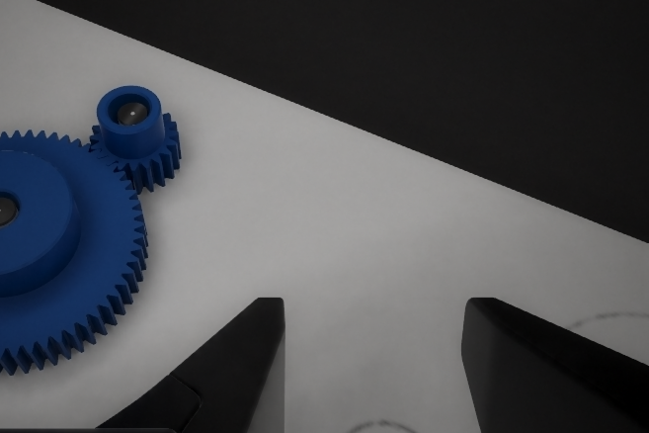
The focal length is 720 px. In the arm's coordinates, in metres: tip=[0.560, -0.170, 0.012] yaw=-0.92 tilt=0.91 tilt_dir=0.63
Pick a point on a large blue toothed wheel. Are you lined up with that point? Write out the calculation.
Large blue toothed wheel: pixel (91, 249)
Where the gripper would land if lowered vertically: (337, 426)
Gap right in the picture ≈ -0.057 m
Gap up in the picture ≈ 0.038 m
Picture right, in the arm's axes = (cos(yaw), sin(yaw)) = (cos(-0.92), sin(-0.92)) = (0.606, -0.796)
Picture up, in the arm's axes = (-sin(yaw), cos(yaw)) = (0.796, 0.606)
Move = gap right × picture right + gap up × picture up = -0.057 × (0.606, -0.796) + 0.038 × (0.796, 0.606) = (-0.004, 0.068) m
Target = tip + move = (0.560, -0.170) + (-0.004, 0.068) = (0.556, -0.102) m
Distance to move = √((-0.004)² + 0.068²) = 0.068 m
Lined up (within 0.02 m)? 0.068 ≥ 0.02, so no
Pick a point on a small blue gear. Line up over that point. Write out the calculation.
Small blue gear: pixel (141, 148)
Where the gripper would land if lowered vertically: (337, 426)
Gap right in the picture ≈ -0.047 m
Gap up in the picture ≈ 0.065 m
Picture right, in the arm's axes = (cos(yaw), sin(yaw)) = (cos(-0.92), sin(-0.92)) = (0.606, -0.796)
Picture up, in the arm's axes = (-sin(yaw), cos(yaw)) = (0.796, 0.606)
Move = gap right × picture right + gap up × picture up = -0.047 × (0.606, -0.796) + 0.065 × (0.796, 0.606) = (0.023, 0.077) m
Target = tip + move = (0.560, -0.170) + (0.023, 0.077) = (0.583, -0.093) m
Distance to move = √(0.023² + 0.077²) = 0.080 m
Already lined up (within 0.02 m)? 0.080 ≥ 0.02, so no
